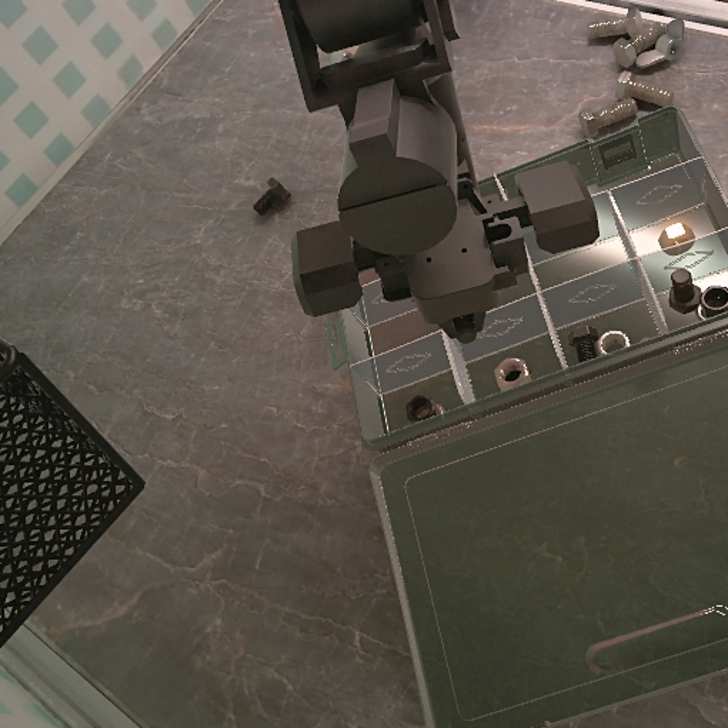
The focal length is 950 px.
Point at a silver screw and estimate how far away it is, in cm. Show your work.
Pixel: (634, 27)
Edges: (588, 36), (642, 19)
Size in pixels = √((642 − 588)² + (36 − 19)²) = 57 px
Physical size ≈ 4.9 cm
Depth = focal length × physical size ÷ size in pixels = 950 × 4.9 ÷ 57 = 81.7 cm
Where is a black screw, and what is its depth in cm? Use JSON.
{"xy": [685, 297], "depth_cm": 67.8}
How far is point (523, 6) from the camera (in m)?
0.925
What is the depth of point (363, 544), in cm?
67.0
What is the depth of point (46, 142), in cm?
102.4
